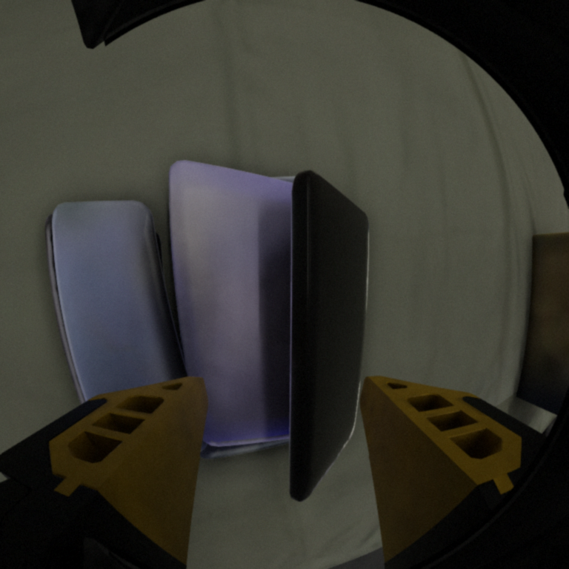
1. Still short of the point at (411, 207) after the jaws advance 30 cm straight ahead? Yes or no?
no
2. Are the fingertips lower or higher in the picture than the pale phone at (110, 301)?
lower
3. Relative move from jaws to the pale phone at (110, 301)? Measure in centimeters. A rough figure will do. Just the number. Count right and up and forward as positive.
-9, +1, +5
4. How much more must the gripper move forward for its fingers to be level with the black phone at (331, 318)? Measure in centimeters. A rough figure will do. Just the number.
4
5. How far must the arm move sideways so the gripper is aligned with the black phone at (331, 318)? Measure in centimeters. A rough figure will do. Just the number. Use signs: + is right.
+2
